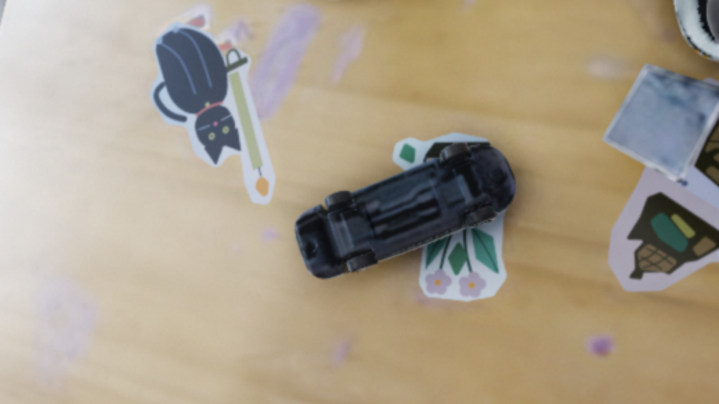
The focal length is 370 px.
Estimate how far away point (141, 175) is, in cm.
16.5
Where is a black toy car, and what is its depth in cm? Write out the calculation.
Pixel: (394, 216)
Edge pixels: (300, 253), (509, 167)
Size in the image = √((509 - 300)² + (253 - 167)²) = 226 px
True size ≈ 7.4 cm
Distance = focal length · true size / size in the image = 370 · 7.4 / 226 = 12.1 cm
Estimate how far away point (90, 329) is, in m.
0.165
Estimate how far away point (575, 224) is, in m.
0.125
